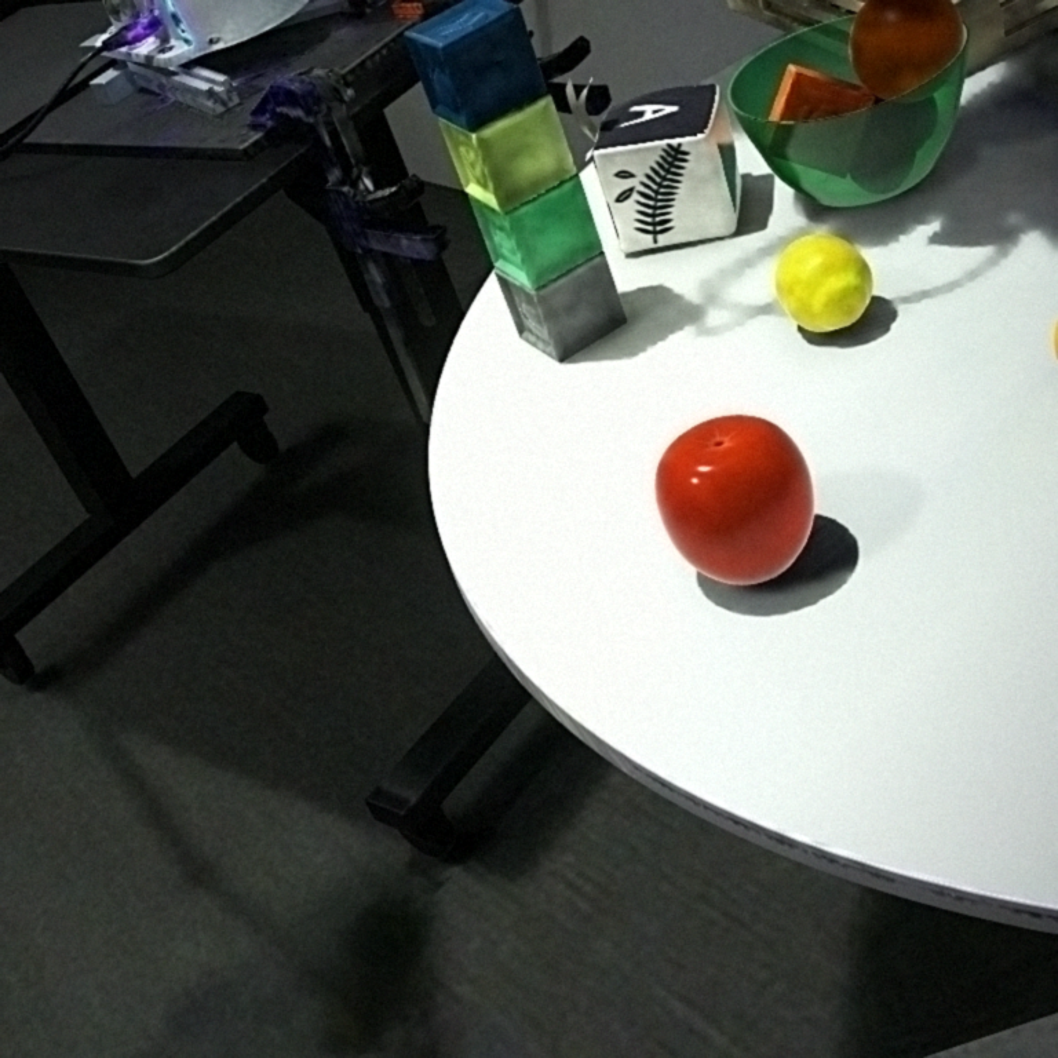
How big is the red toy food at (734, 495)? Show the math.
Actual span ≈ 8.3 cm
Edge pixels: (709, 418), (763, 581)
Span in pixels = √((763 - 709)² + (581 - 418)²) = 172 px
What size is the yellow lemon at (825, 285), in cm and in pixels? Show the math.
Actual span ≈ 5.8 cm
Edge pixels: (793, 242), (852, 322)
Span in pixels = √((852 - 793)² + (322 - 242)²) = 99 px
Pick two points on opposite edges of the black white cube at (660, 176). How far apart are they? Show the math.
Actual span ≈ 10.5 cm
Edge pixels: (646, 93), (673, 245)
Span in pixels = √((673 - 646)² + (245 - 93)²) = 154 px
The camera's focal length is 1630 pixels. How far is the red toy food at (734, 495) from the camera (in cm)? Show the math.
Depth = focal length × actual span / span in pixels = 1630 × 8.3 / 172 = 78.7 cm
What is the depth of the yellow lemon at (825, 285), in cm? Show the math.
Depth = focal length × actual span / span in pixels = 1630 × 5.8 / 99 = 95.5 cm
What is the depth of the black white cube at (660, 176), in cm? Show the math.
Depth = focal length × actual span / span in pixels = 1630 × 10.5 / 154 = 111.1 cm
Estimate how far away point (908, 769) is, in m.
0.68
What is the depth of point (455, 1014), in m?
1.61
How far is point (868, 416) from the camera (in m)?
0.88
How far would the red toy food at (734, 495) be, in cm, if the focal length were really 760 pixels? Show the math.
Depth = focal length × actual span / span in pixels = 760 × 8.3 / 172 = 36.7 cm
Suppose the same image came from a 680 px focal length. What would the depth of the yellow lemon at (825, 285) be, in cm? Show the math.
Depth = focal length × actual span / span in pixels = 680 × 5.8 / 99 = 39.8 cm
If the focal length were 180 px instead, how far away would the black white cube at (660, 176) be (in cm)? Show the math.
Depth = focal length × actual span / span in pixels = 180 × 10.5 / 154 = 12.3 cm
